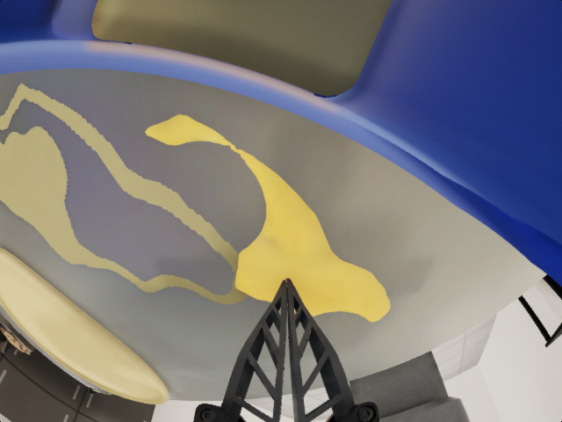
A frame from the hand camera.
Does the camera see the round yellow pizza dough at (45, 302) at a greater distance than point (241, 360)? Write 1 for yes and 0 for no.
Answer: 1
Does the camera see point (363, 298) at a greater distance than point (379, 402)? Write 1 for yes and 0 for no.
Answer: 0
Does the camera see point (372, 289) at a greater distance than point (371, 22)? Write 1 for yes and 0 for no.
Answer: 1
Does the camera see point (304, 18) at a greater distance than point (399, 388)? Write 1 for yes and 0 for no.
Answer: 0
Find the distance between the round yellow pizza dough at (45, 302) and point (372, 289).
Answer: About 29.2 centimetres
